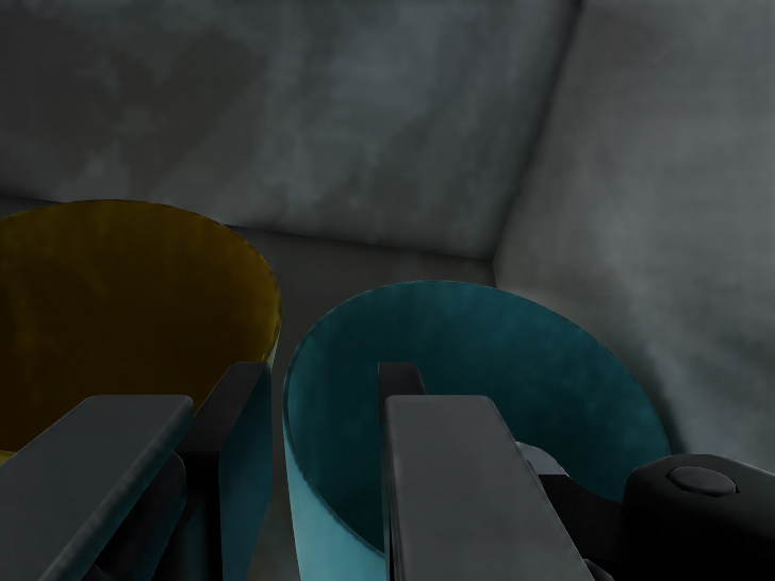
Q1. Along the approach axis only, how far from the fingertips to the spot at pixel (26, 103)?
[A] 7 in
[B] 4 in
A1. [A]

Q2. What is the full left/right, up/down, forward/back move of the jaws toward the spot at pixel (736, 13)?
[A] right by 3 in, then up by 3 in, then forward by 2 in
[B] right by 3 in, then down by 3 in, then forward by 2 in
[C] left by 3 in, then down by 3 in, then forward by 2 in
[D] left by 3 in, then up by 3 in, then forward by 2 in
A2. [A]

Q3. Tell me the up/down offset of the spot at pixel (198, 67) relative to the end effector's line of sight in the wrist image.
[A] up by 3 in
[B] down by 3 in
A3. [A]

